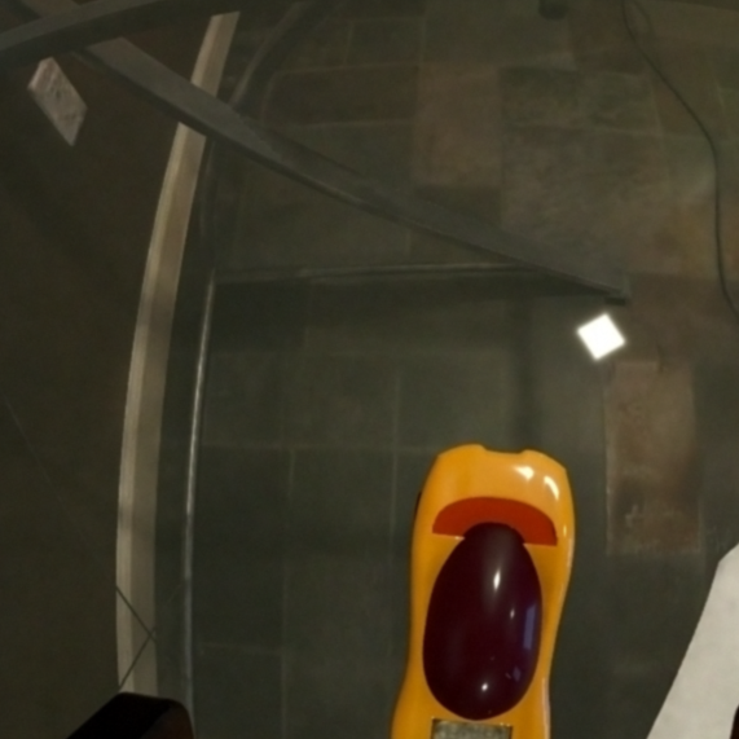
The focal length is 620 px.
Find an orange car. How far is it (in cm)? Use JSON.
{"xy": [475, 676], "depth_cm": 10.3}
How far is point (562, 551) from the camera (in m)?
0.110
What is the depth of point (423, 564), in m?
0.111
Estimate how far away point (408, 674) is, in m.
0.109
